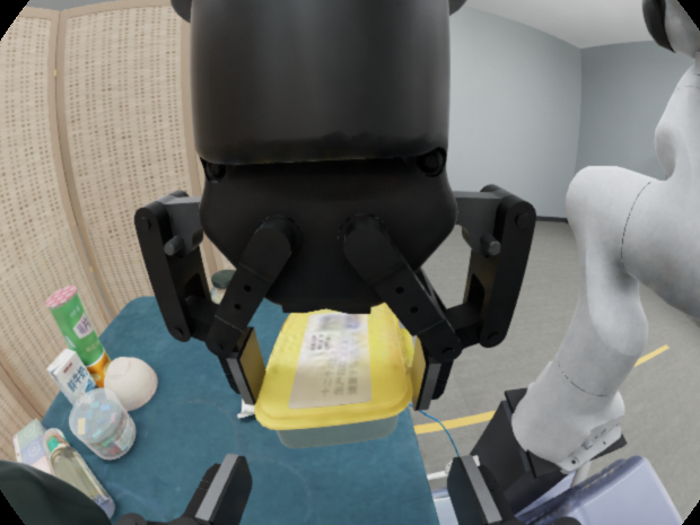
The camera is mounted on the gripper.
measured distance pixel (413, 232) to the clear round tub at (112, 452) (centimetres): 50
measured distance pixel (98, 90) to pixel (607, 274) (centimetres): 118
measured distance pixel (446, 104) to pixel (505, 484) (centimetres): 52
